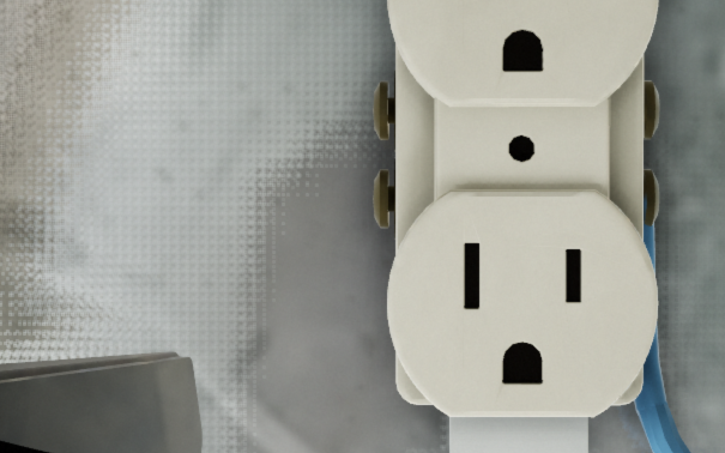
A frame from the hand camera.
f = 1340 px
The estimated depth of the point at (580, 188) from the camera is 167 millimeters.
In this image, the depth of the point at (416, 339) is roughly 167 millimeters.
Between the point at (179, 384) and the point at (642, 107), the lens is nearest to the point at (179, 384).
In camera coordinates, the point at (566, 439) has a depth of 172 millimeters.
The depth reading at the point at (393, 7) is 167 millimeters.
